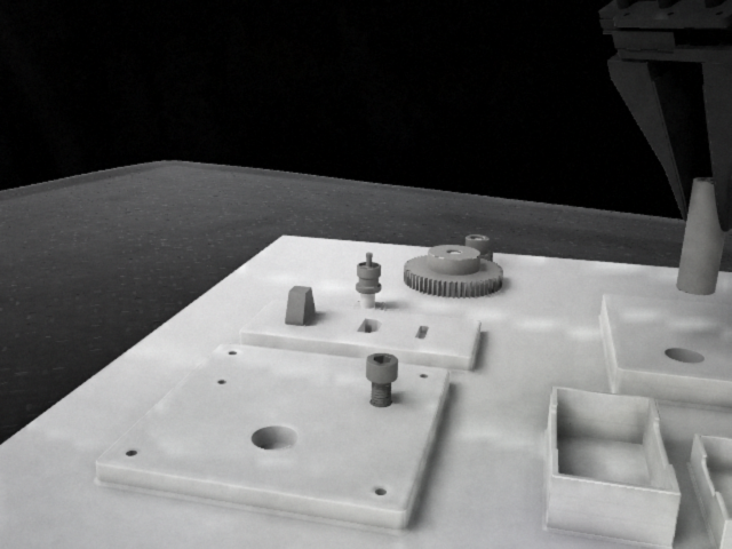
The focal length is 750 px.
Q1. How far does the camera sit from the grey block at (305,303)? (Unit: centimetres) Just the number.
A1. 38.5

Q2. What's the depth of the grey cylinder at (702,204) in this frame? (Unit: centimetres) Just the number.
A2. 31.8

Q3. Camera distance of the large grey gear at (458,271)? (Unit: centimetres) Just the number.
A3. 46.3

Q4. what is distance of the small grey fastener at (379,372) to the camera
(Unit: centimetres) Just the number.
A4. 29.6

Q5. quick q: pixel (674,54) under 18cm from the cam? Reply YES or NO.
A5. NO.

Q6. The small grey fastener at (379,372) and the grey block at (305,303): distance? (Unit: centimetres) Just the number.
A6. 9.8

Q7. Relative to the camera, is pixel (151,421) farther off than pixel (285,361)? Reply YES or NO.
A7. NO.

Q8. Which one's nearer, pixel (468,470) or pixel (270,193)?
A8. pixel (468,470)

